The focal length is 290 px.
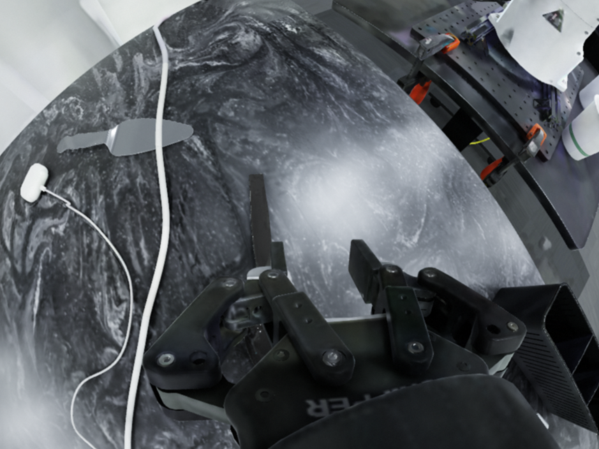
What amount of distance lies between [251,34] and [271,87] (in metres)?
0.13

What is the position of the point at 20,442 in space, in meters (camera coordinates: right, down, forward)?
(-0.460, 0.359, 0.224)

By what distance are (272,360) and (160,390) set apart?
0.04 metres

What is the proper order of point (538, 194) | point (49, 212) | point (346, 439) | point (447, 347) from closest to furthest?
point (346, 439), point (447, 347), point (49, 212), point (538, 194)

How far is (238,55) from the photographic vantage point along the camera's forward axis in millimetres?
384

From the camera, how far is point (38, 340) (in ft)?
0.90

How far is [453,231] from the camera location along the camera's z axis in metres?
0.33

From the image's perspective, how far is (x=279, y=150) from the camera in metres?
0.35

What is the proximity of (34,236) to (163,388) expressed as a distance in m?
0.43

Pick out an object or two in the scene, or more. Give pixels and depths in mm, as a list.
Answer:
- black cutlery holder (550, 355): 207 mm
- thin white cable (81, 382): 254 mm
- paper cup (596, 133): 284 mm
- flat grey utensil (122, 141): 343 mm
- thick white cable (159, 166): 328 mm
- white rounded block (34, 176): 309 mm

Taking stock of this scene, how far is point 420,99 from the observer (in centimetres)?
49.8

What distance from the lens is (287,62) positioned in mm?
382

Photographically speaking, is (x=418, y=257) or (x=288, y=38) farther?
(x=288, y=38)

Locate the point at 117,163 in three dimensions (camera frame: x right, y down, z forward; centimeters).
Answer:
(-24.4, -8.5, 33.8)

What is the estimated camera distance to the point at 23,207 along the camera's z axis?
319mm

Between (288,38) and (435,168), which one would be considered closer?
(435,168)

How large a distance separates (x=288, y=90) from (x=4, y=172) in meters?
0.52

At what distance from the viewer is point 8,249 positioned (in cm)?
30.3
